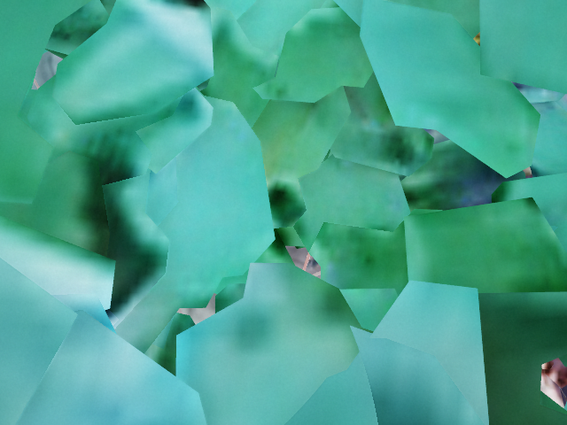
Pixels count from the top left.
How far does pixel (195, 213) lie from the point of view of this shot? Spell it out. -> seven centimetres
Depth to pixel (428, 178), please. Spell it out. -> eleven centimetres
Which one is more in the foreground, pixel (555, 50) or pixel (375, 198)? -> pixel (555, 50)
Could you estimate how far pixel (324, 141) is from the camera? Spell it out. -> nine centimetres
